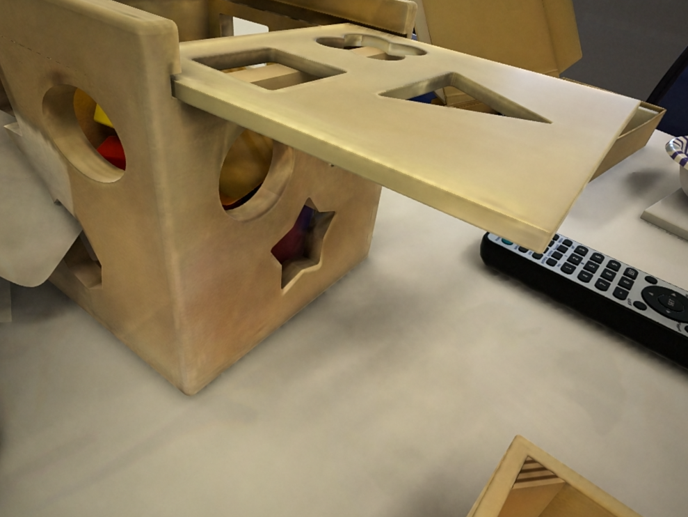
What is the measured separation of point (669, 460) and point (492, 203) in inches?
7.36

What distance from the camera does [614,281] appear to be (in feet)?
0.860

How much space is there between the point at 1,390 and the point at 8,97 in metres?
0.114

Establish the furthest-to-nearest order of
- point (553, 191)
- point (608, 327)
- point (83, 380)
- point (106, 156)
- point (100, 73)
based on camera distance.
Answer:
point (608, 327) → point (106, 156) → point (83, 380) → point (100, 73) → point (553, 191)

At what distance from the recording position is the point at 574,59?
0.563 metres

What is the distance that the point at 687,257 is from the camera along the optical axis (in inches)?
13.30

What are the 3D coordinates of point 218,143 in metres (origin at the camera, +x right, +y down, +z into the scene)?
(-0.039, -0.035, 0.140)

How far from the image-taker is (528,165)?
10.1 centimetres

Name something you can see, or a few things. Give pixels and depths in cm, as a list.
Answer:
- wooden shape sorter cube (332, 132): 10.3 cm

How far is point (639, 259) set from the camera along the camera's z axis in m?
0.327

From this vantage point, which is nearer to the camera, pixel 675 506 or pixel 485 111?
pixel 675 506

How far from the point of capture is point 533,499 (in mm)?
119

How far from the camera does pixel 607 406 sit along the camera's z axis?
216 mm

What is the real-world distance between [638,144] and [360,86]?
1.595ft

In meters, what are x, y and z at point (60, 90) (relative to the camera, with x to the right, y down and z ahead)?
(-0.094, -0.055, 0.150)

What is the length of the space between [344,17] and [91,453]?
0.702ft

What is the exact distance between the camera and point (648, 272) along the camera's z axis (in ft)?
1.033

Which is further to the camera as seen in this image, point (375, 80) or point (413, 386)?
point (413, 386)
